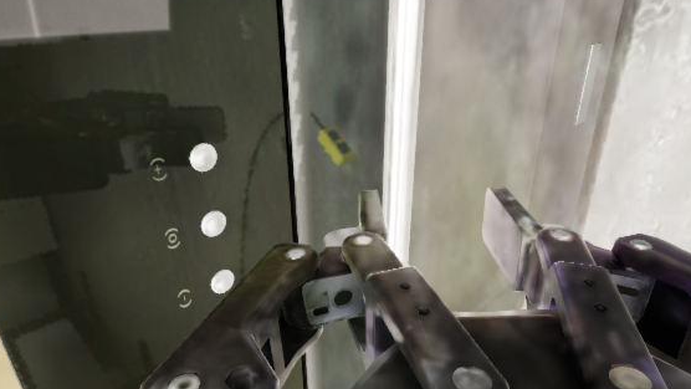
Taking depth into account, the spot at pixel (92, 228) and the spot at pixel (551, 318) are 15 centimetres apart.
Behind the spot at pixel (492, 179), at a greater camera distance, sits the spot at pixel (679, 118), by 23 centimetres.
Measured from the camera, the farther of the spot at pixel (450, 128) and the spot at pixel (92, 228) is the spot at pixel (450, 128).
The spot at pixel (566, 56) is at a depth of 42 centimetres.
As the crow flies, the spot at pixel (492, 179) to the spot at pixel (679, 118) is 40 centimetres.
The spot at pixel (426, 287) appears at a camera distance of 9 centimetres.
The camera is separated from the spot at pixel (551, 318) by 10 centimetres.
